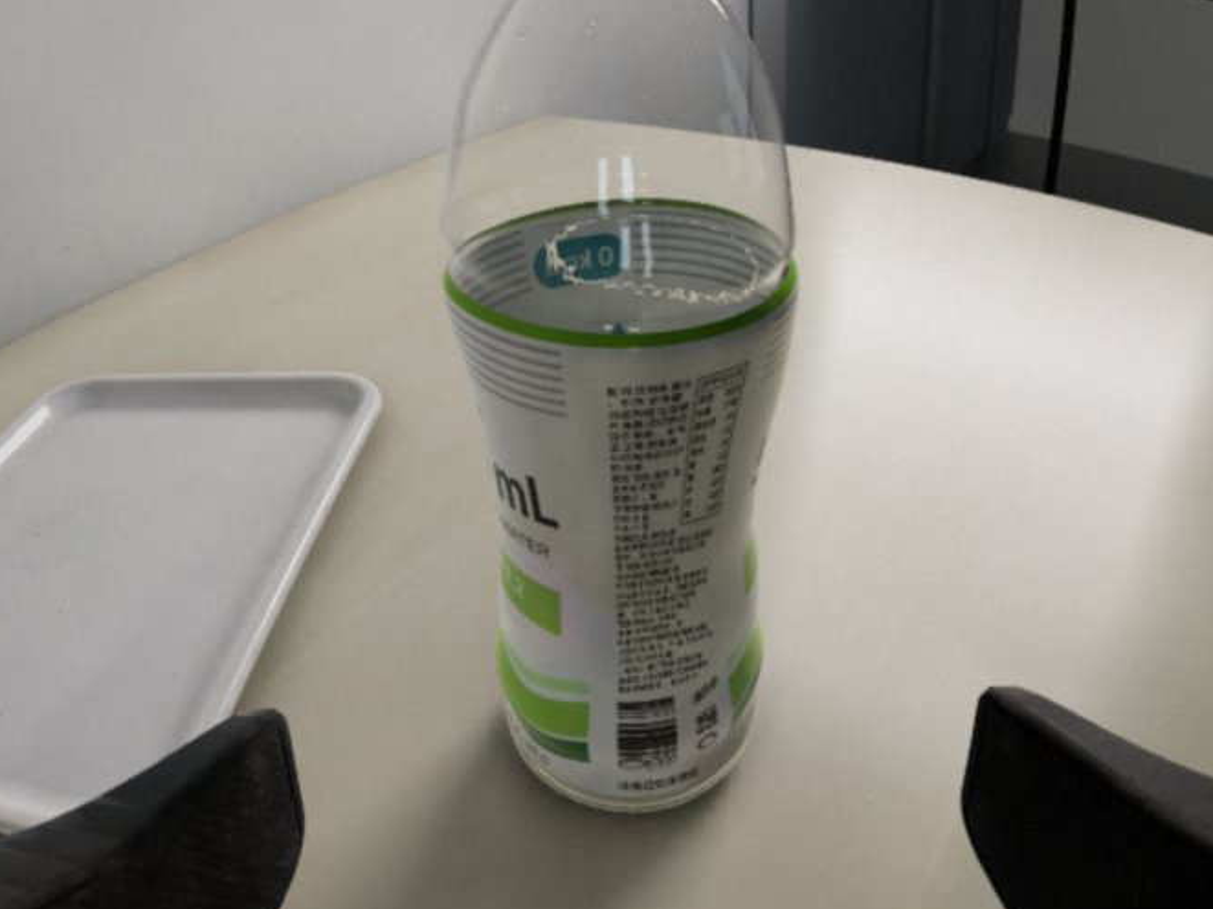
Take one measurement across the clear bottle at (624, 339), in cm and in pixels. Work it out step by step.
Real size: about 6.1 cm
Endpoints: (458, 348), (792, 330)
Apparent size = sqrt((792 - 458)^2 + (348 - 330)^2) = 334 px
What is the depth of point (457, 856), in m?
0.214
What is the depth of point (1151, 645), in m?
0.253
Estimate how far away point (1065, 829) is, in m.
0.088
